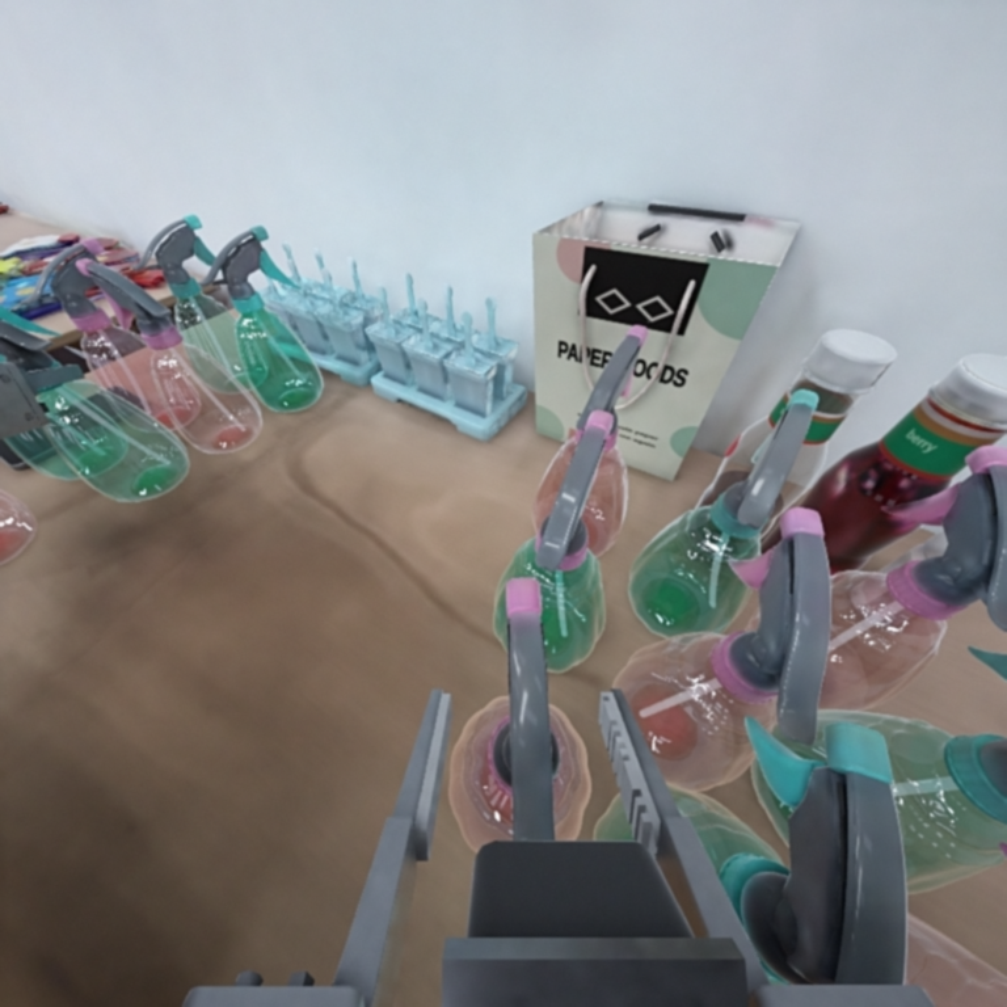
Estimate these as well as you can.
**The green spray bottle @ (283, 383): how wide? Answer in a sentence.**
In reality, the green spray bottle @ (283, 383) is 8.0 centimeters wide.

**How far away does the green spray bottle @ (283, 383) sit from the point where this was shot? Answer in a sentence.**
From the lens, the green spray bottle @ (283, 383) is about 48.9 centimeters away.

